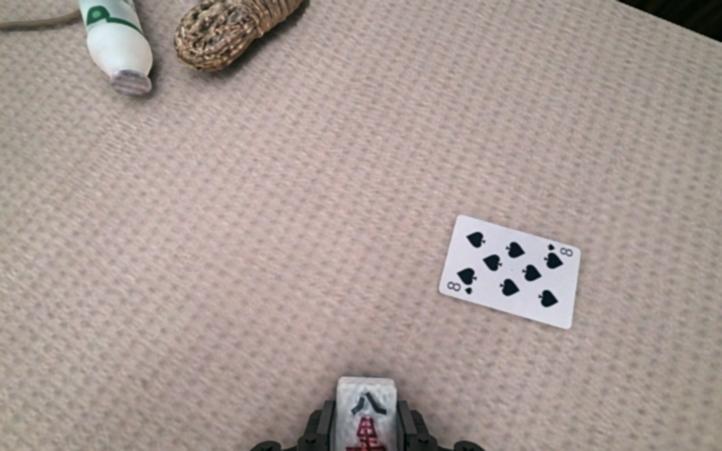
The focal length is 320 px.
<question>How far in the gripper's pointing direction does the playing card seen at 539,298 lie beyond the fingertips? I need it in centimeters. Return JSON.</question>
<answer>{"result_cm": 2.4}</answer>
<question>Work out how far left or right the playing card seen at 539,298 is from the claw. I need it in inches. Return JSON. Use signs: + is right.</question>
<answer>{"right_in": 4.5}</answer>
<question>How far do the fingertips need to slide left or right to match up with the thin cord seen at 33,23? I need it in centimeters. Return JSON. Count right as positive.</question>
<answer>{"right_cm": -26.4}</answer>
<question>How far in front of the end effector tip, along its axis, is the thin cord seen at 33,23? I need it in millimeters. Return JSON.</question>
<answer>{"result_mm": 52}</answer>
